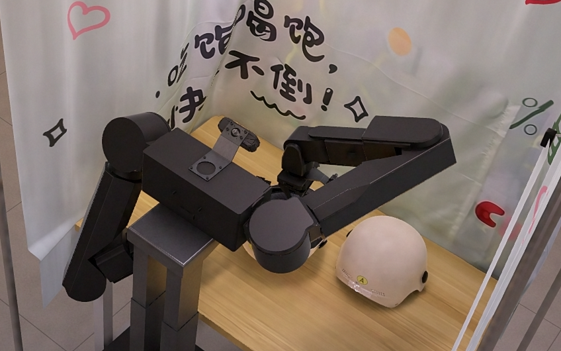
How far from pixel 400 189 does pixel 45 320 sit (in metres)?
1.581

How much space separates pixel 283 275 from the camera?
2332mm

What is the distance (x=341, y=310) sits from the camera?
227.7 cm

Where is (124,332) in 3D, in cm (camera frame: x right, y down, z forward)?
(-46.4, 46.6, 273.3)

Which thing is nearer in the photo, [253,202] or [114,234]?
[253,202]

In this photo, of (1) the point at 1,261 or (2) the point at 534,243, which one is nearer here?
(2) the point at 534,243

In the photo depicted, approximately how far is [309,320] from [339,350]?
0.344 feet

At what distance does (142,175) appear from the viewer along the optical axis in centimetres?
196.5

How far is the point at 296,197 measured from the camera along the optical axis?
185.8 centimetres

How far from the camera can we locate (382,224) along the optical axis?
2298 millimetres

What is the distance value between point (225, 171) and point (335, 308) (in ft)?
1.832

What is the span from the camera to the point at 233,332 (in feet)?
7.187

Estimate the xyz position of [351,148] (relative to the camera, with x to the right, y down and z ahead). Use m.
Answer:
(0.154, -0.058, 2.007)

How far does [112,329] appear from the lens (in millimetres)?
2711

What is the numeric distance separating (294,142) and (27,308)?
1396 millimetres

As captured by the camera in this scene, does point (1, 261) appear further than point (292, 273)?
Yes

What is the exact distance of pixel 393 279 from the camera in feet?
7.359
